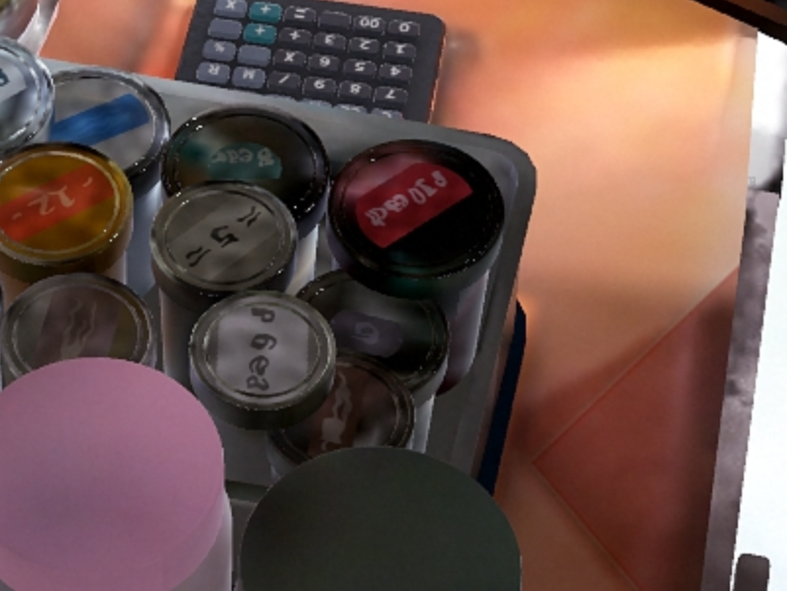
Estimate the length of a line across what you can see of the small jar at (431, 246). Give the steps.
True span ≈ 8.2 cm
Edge pixels: (359, 155), (482, 310)
Span in the image = √((482 − 359)² + (310 − 155)²) = 198 px
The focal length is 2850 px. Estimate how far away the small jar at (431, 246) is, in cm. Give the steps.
Distance from the camera = focal length × true span ÷ span in the image = 2850 × 8.2 ÷ 198 = 118.0 cm
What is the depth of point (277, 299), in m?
1.093
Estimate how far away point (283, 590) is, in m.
0.957
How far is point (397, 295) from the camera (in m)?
1.138
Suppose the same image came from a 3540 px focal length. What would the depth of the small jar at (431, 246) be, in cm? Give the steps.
Distance from the camera = focal length × true span ÷ span in the image = 3540 × 8.2 ÷ 198 = 146.6 cm
